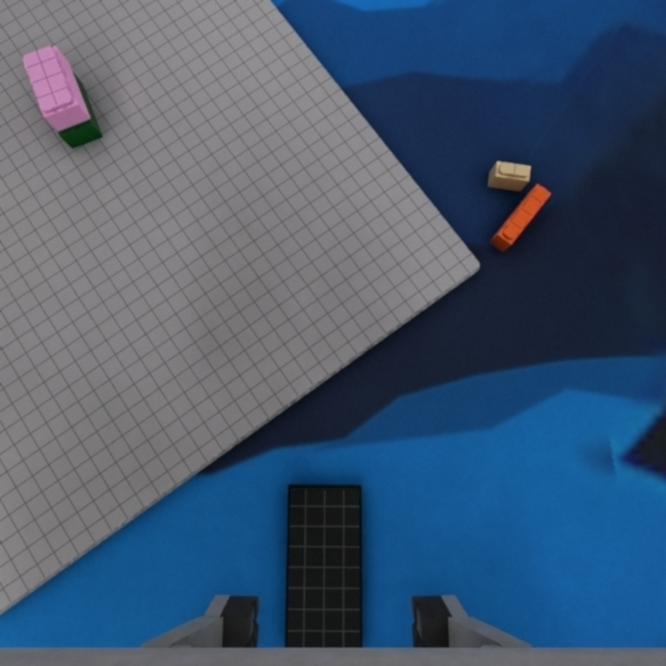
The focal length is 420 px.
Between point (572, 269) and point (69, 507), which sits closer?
point (69, 507)

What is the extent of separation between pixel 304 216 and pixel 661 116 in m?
0.186

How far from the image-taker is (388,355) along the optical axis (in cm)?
19.3

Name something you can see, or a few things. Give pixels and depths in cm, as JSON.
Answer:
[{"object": "pink toy brick", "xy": [49, 65], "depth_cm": 18.4}, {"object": "black toy block", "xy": [330, 521], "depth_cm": 17.7}, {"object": "orange toy block", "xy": [539, 193], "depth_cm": 19.2}, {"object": "small beige toy block", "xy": [502, 178], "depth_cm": 19.6}]

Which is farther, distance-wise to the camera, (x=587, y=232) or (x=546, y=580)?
(x=587, y=232)

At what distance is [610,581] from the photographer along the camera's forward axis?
0.178 m

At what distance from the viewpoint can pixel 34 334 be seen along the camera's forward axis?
0.623 feet

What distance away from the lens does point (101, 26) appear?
213 mm

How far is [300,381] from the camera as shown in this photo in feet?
0.613

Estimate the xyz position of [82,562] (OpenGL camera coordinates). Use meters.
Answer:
(-0.107, -0.098, -0.180)

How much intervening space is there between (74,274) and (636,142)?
0.914ft

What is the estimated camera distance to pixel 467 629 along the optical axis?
0.397 feet

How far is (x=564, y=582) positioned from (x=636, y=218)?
0.169 metres

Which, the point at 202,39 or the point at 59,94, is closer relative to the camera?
the point at 59,94

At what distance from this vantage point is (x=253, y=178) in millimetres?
201

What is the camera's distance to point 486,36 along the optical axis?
21.7 cm

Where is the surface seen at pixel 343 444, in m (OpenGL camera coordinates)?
(0.005, -0.049, -0.187)

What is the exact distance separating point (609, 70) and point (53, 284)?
0.292 m
